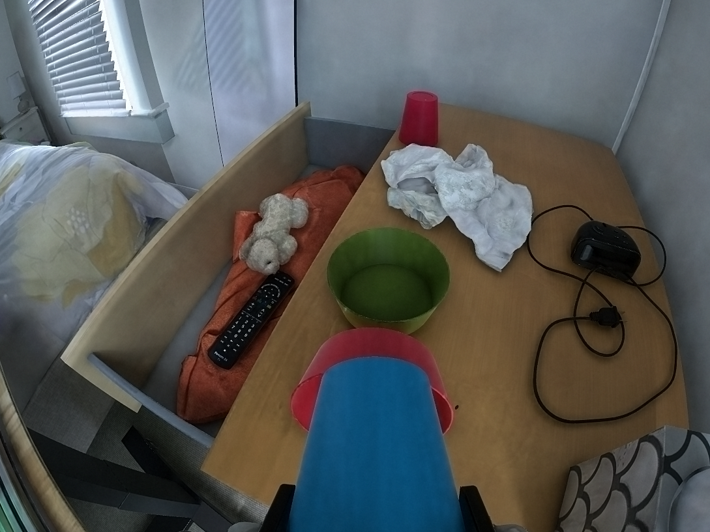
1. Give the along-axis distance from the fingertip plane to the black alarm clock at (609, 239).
approx. 24.8 cm
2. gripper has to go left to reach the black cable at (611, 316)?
no
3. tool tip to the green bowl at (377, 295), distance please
approx. 24.7 cm
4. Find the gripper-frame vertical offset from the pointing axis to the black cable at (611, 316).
up by 4.3 cm
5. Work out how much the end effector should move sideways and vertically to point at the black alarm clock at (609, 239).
right by 29.7 cm / up by 13.7 cm
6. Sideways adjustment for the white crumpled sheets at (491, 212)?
right by 14.8 cm
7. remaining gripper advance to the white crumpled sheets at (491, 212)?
approx. 31.5 cm
